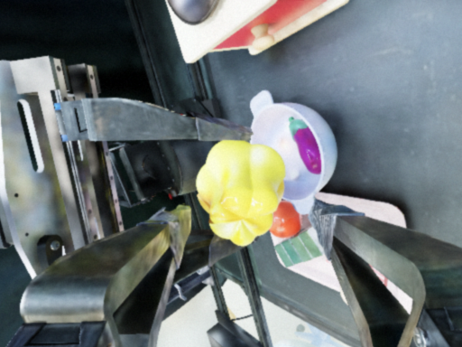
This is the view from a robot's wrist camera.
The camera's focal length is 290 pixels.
Along the tool axis, the spot at x=251, y=142 sits beyond the tool tip by 23.9 cm.
The left-right offset of the spot at x=251, y=142 with respect to the end effector is 1.0 cm to the right.
